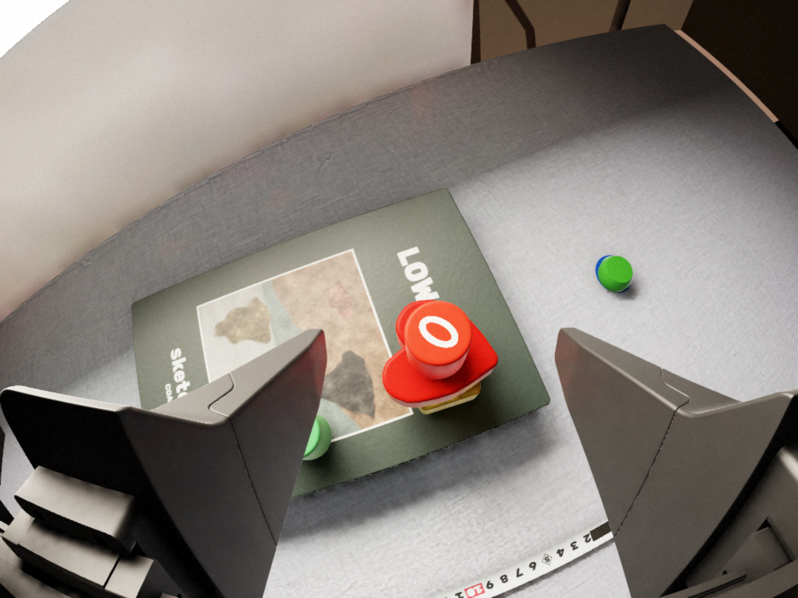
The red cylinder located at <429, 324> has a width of 2.8 centimeters.
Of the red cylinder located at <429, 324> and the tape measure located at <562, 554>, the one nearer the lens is the red cylinder.
